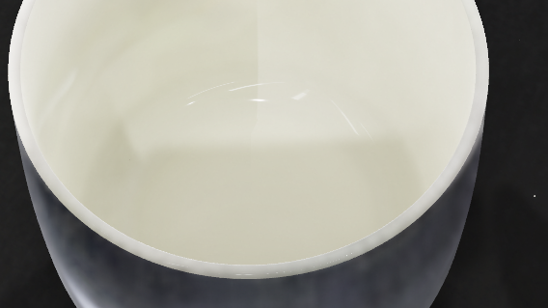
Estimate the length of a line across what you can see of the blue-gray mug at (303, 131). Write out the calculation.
Physical size ≈ 8.4 cm
Opposite edges: (59, 276), (482, 25)
Size in pixels = √((482 - 59)² + (276 - 25)²) = 492 px
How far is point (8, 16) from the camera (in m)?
0.253
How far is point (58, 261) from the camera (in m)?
0.157
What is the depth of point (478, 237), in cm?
21.4
